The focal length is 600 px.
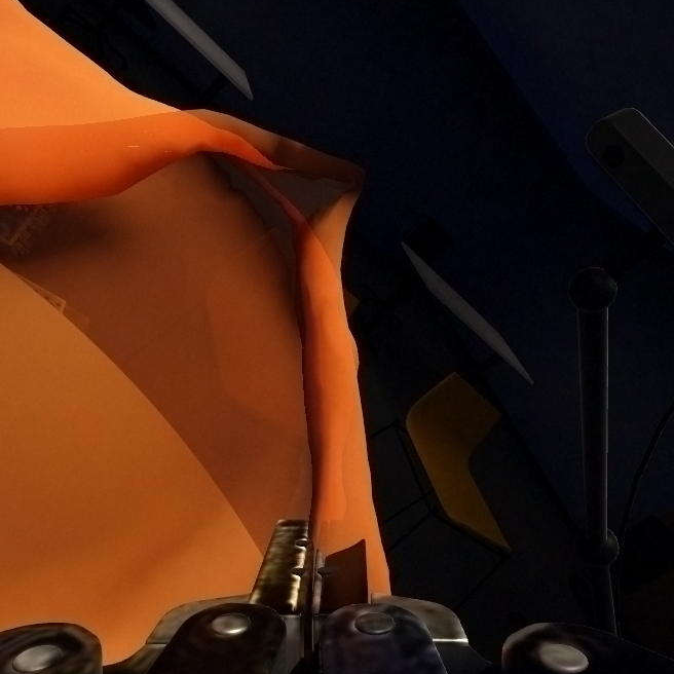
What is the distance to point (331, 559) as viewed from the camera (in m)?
0.089

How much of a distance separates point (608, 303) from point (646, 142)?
0.113 meters

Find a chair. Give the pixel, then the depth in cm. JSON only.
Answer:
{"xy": [448, 473], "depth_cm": 201.0}

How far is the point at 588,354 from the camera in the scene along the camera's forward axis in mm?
472

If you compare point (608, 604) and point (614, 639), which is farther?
point (608, 604)

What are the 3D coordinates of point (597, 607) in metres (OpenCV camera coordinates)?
(0.304, 0.316, 0.693)

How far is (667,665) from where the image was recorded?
5.6 cm

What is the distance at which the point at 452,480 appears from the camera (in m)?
1.994

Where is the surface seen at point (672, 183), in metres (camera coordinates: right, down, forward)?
(0.222, -0.101, 0.390)

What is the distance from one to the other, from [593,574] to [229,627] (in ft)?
2.423

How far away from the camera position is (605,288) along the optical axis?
1.387ft

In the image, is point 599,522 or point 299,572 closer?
point 299,572

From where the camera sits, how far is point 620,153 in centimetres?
40.7

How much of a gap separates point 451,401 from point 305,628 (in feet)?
6.554

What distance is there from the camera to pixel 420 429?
1997mm

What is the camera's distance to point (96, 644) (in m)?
0.061

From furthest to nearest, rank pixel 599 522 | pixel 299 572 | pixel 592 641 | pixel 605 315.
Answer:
pixel 599 522 → pixel 605 315 → pixel 299 572 → pixel 592 641

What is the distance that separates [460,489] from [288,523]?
1.996 m
